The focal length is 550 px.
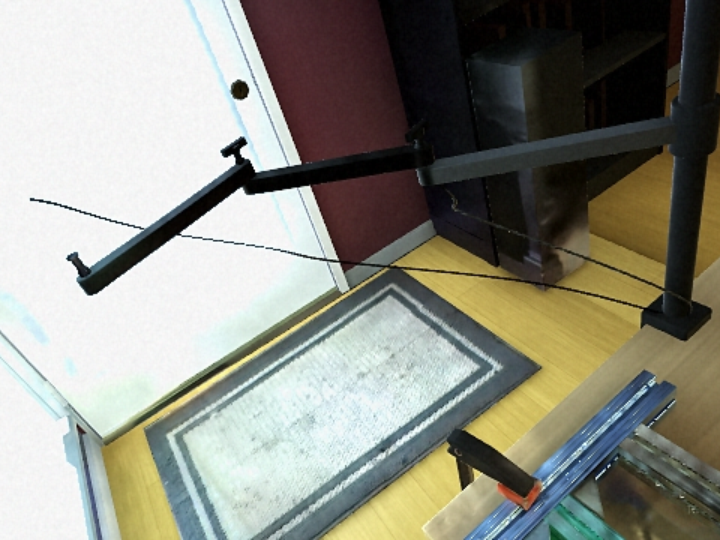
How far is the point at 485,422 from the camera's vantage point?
158.6 centimetres

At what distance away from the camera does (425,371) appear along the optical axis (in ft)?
5.832

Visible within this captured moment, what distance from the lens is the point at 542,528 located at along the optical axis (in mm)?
544

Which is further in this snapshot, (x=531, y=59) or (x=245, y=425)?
(x=245, y=425)

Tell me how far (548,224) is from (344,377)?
827 mm

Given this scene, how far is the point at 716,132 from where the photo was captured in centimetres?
55.8

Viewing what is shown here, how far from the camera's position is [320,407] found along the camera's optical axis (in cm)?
177.7

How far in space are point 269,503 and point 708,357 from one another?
124.3cm

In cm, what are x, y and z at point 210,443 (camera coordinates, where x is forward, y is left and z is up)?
(178.1, 49.4, -57.3)

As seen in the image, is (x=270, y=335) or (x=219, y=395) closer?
(x=219, y=395)

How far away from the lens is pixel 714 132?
556mm

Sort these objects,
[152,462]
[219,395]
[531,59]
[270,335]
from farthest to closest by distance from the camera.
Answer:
1. [270,335]
2. [219,395]
3. [152,462]
4. [531,59]

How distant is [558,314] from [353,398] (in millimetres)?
724

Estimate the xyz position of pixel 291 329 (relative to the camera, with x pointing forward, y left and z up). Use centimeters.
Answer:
(211.9, 26.8, -23.1)

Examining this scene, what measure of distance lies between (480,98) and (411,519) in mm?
1190

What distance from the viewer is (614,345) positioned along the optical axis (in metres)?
1.673

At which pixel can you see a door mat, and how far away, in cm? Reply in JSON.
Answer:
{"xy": [345, 368], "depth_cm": 187.8}

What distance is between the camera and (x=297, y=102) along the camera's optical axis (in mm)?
1770
